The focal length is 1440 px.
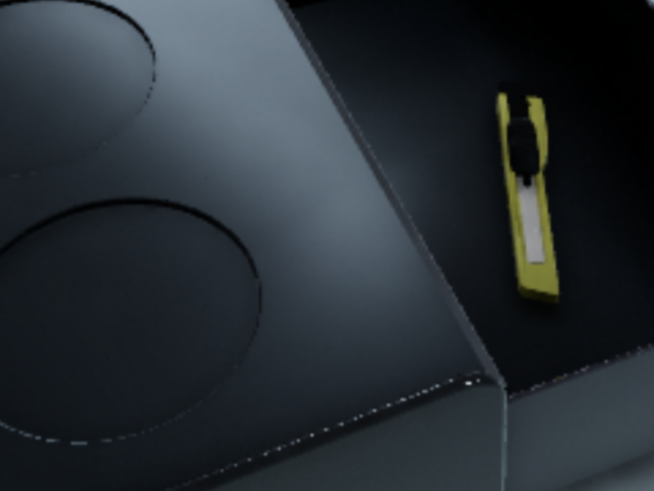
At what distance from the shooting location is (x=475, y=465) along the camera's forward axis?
15.54 inches

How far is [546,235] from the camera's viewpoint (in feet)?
1.594

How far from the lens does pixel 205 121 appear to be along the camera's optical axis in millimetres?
450

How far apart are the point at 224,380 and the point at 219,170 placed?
7.6 centimetres

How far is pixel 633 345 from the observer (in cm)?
46.2

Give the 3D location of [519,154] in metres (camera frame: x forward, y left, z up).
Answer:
(0.506, -0.068, 0.032)

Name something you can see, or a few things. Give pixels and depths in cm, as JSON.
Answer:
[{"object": "black box", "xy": [113, 366], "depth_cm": 39.6}, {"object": "yellow utility knife", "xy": [527, 132], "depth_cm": 51.2}]

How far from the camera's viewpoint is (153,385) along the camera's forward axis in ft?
1.283

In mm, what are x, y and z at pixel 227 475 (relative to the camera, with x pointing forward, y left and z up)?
(354, 23, -55)

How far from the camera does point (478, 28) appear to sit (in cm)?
56.6

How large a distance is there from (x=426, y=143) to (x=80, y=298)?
0.531 feet

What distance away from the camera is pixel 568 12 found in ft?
1.814

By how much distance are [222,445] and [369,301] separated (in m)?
0.058

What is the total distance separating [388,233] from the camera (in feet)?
1.361

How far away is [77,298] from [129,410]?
4.2 cm
